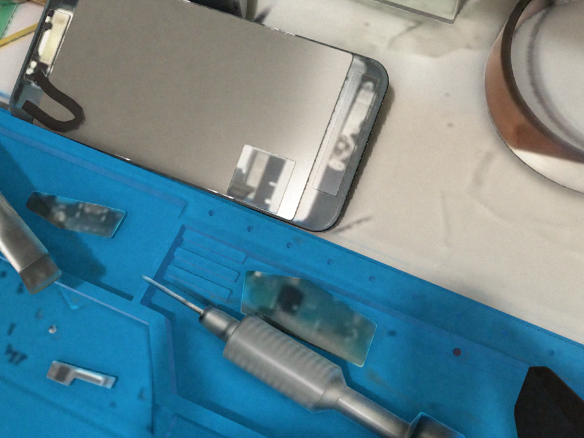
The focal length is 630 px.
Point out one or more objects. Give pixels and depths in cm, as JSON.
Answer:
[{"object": "silver precision screwdriver", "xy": [254, 349], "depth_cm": 19.2}, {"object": "green circuit board", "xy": [306, 315], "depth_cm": 20.9}, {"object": "small dark circuit board", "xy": [74, 221], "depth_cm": 22.5}, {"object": "brown tape roll", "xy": [540, 146], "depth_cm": 21.9}, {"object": "small metal bracket", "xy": [62, 369], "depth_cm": 20.7}]

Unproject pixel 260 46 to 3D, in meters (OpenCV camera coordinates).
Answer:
(-0.011, -0.062, 0.228)

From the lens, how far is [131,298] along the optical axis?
21.6cm

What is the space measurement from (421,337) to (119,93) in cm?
14.0

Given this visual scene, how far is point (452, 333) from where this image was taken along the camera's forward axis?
0.655 feet

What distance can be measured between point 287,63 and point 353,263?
7.6cm

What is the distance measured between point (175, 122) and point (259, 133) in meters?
0.032

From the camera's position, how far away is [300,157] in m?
0.222

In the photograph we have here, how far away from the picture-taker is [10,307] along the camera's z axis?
0.717ft

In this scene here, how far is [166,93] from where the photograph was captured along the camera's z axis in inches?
9.14

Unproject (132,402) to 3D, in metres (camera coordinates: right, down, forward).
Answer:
(-0.052, 0.060, 0.205)

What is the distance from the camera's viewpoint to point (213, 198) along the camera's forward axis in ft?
0.721

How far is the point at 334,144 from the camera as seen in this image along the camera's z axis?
0.724 ft

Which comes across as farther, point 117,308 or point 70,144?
point 70,144

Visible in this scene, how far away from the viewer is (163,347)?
202 mm

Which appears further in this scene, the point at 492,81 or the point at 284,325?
the point at 492,81
